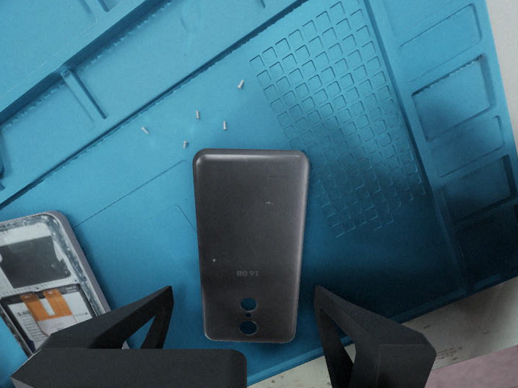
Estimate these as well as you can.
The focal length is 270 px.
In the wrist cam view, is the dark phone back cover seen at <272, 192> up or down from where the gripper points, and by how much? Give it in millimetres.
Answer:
The dark phone back cover seen at <272, 192> is 60 millimetres up.
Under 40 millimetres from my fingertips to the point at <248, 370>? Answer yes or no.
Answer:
No.
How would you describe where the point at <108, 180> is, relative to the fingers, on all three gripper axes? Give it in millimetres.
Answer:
Estimate: 85 millimetres to the left, 66 millimetres up and 29 millimetres forward.
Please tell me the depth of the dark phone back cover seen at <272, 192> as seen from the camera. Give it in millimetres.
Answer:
Roughly 165 millimetres from the viewpoint.
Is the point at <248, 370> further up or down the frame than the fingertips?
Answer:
In the frame, the point at <248, 370> appears further down.
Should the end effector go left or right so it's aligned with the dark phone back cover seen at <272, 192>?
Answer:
The answer is right.
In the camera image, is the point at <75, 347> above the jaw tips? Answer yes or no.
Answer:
No.
